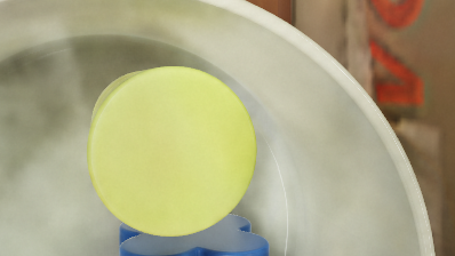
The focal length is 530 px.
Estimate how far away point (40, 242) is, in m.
0.145
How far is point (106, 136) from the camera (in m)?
0.088
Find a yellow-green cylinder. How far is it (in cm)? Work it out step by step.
Position in the image: (159, 121)
Edges: (172, 66), (172, 236)
Size in the image = 236 - 66 = 170 px
Physical size ≈ 3.0 cm
Depth = focal length × physical size / size in the image = 530 × 3.0 / 170 = 9.4 cm
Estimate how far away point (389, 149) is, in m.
0.099
